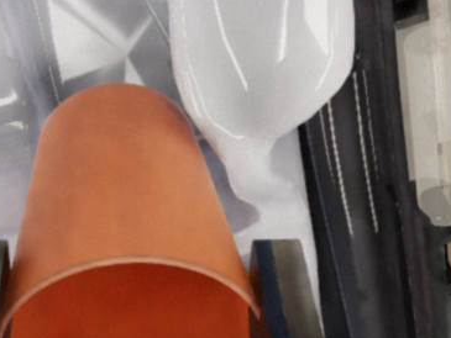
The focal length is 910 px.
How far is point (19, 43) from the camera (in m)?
0.18
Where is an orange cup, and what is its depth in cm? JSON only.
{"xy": [111, 237], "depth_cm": 12.6}
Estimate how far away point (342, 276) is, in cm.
21.6
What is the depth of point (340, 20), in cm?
14.4
